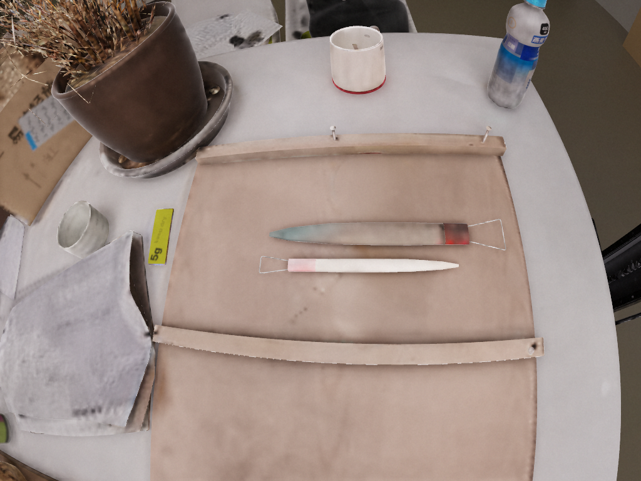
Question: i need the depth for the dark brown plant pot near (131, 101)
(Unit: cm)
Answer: Around 34.6 cm.

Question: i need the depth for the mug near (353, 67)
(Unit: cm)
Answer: Around 42.9 cm.

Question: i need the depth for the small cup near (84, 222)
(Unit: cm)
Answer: Around 45.1 cm.

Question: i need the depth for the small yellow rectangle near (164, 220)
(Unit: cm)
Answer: Around 42.8 cm.

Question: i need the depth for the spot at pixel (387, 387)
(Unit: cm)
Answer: Around 30.5 cm.

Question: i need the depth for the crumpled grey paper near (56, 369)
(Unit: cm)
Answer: Around 34.1 cm.

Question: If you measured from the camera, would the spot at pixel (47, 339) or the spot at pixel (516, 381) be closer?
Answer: The spot at pixel (516, 381) is closer to the camera.

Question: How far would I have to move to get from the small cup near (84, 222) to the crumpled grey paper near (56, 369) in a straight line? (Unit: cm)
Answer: My estimate is 25.2 cm.

